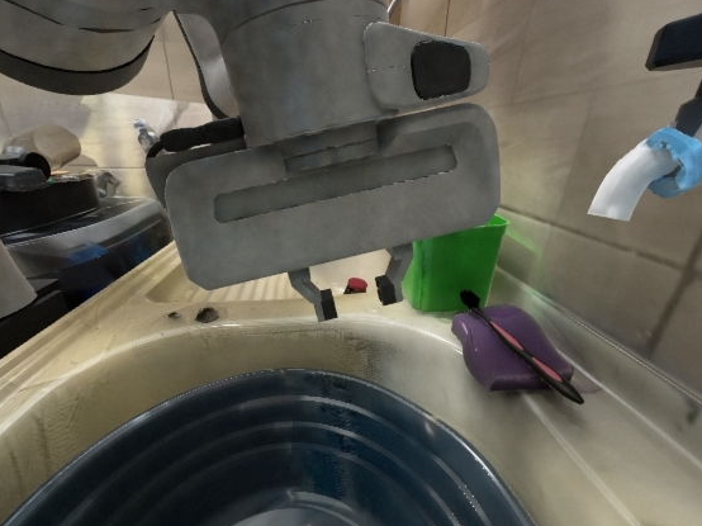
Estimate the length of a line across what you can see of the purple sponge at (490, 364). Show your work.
Real size ≈ 4.7 cm
Opposite edges: (475, 380), (508, 347)
Size in pixels = √((508 − 475)² + (380 − 347)²) = 47 px
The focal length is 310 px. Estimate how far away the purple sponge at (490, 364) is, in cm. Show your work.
Distance = focal length × real size / size in pixels = 310 × 4.7 / 47 = 31.0 cm
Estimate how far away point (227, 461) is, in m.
0.35
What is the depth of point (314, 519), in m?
0.36
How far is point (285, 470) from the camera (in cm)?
38.0
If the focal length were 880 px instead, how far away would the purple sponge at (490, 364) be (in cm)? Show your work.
Distance = focal length × real size / size in pixels = 880 × 4.7 / 47 = 88.0 cm
